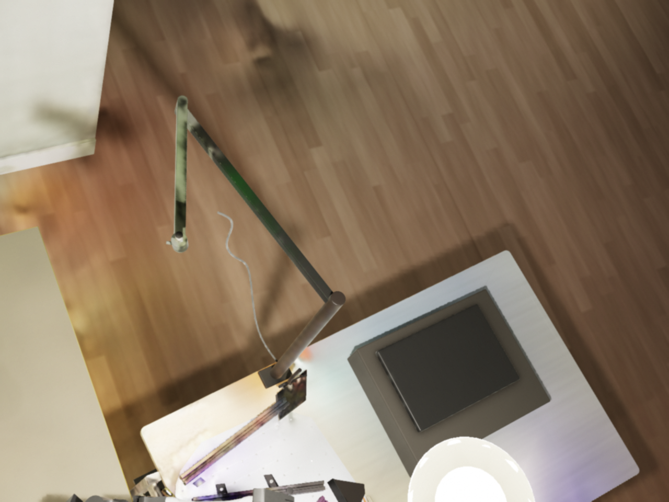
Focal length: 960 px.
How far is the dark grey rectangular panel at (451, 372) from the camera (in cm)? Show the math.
Physical size ≈ 23.4 cm
Edges: (427, 327), (469, 406)
Size in the image = sqrt((469 - 427)^2 + (406 - 327)^2) = 89 px
Distance = focal length * physical size / size in the image = 960 * 23.4 / 89 = 252.4 cm
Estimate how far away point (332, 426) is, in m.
2.500
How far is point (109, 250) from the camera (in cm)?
342.4
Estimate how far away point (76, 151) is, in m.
3.484
